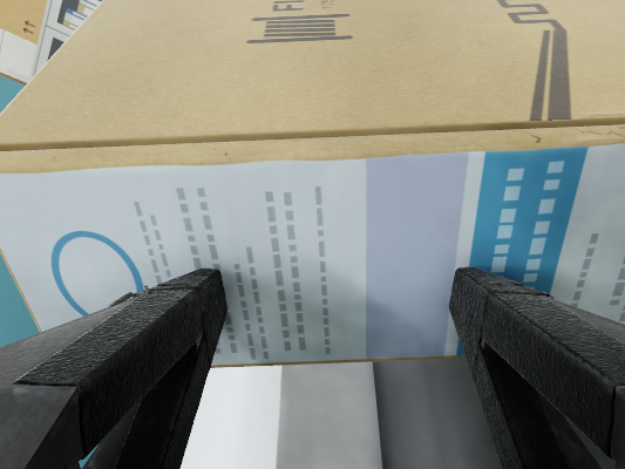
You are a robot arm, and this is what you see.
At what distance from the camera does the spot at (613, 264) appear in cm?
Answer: 14.3 cm
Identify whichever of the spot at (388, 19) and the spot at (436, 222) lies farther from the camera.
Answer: The spot at (388, 19)
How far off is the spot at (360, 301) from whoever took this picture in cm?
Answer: 14.9 cm
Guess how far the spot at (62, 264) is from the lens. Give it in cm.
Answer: 14.2 cm
